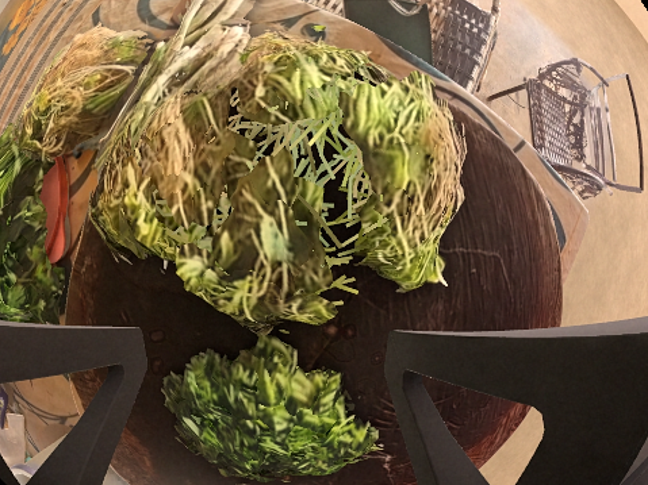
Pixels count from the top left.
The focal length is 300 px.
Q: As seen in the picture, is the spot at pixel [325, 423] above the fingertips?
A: Nope.
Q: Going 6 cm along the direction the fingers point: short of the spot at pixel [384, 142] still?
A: Nope
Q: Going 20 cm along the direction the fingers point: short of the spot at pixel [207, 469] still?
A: Nope
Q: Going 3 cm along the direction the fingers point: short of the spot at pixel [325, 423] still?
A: Yep
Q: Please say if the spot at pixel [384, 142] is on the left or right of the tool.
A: Right, I think.
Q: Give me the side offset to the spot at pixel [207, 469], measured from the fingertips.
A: 5.3 cm left, approximately.
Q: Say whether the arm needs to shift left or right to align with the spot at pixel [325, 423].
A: Hmm, right.
